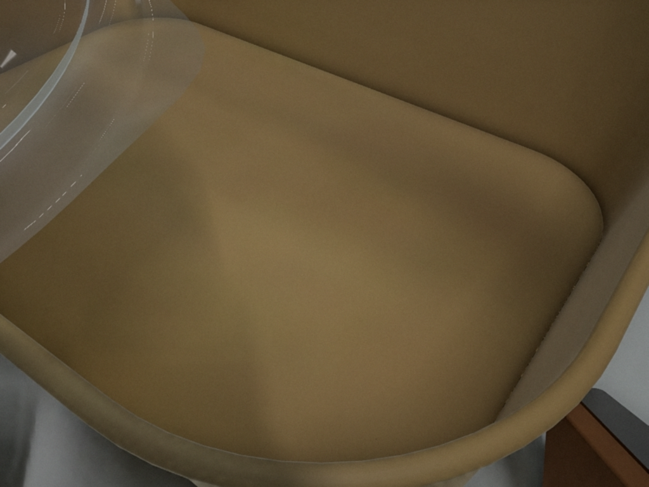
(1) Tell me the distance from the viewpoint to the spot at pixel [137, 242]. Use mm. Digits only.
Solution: 114
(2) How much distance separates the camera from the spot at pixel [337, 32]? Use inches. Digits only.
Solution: 6.1
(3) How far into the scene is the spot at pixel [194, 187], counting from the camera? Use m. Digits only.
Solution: 0.125
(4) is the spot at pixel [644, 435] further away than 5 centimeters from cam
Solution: Yes.
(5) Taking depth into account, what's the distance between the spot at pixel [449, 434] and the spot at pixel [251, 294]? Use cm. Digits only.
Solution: 4.0
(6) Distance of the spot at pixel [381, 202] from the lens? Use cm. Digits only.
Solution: 12.2
